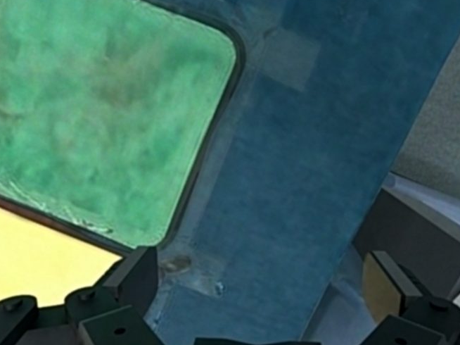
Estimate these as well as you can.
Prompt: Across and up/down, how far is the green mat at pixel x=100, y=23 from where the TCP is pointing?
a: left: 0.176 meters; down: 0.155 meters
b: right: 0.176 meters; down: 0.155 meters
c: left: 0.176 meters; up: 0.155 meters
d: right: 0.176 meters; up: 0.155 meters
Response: c

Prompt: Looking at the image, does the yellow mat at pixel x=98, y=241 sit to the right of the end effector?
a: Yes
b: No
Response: b

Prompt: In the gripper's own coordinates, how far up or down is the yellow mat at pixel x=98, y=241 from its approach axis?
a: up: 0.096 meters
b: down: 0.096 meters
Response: b

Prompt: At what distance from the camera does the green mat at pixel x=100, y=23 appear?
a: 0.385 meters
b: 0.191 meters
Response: a

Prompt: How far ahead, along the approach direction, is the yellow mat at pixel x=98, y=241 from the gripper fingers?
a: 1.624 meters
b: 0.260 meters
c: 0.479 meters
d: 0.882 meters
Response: b

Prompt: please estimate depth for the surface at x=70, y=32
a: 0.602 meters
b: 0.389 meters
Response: b

